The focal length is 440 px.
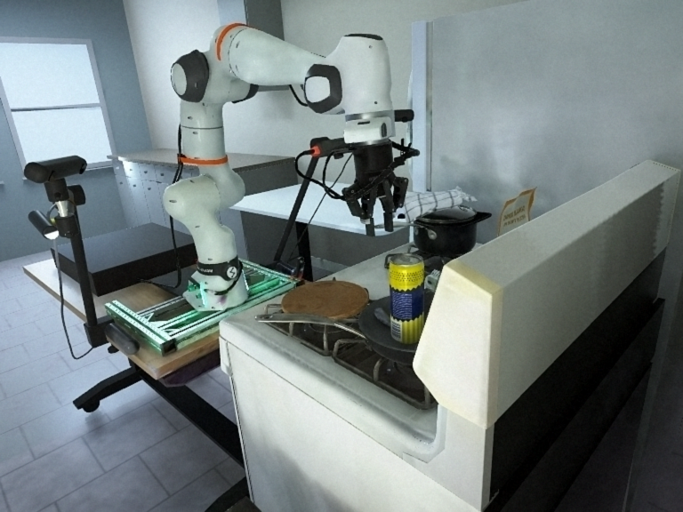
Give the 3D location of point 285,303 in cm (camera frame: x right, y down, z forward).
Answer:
(-11.6, 9.8, 91.1)

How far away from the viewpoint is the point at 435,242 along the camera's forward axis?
1.12 metres

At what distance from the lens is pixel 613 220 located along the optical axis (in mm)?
644

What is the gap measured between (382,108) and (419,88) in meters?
0.65

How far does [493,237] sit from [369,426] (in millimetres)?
825

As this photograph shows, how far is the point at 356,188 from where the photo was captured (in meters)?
0.81

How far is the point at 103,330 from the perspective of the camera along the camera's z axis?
1319mm

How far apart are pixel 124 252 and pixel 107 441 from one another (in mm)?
861

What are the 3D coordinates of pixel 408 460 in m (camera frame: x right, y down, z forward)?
(0.089, 0.272, 0.589)

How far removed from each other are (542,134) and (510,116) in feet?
0.31

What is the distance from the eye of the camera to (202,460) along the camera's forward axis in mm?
1794

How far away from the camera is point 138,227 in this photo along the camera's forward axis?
206.6cm

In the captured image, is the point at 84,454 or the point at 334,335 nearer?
the point at 334,335

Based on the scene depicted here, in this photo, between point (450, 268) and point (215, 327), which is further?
point (215, 327)

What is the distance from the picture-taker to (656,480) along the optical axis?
1526 millimetres

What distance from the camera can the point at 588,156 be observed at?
1049 millimetres

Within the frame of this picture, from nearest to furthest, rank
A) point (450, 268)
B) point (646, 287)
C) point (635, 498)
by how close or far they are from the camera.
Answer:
point (450, 268), point (646, 287), point (635, 498)
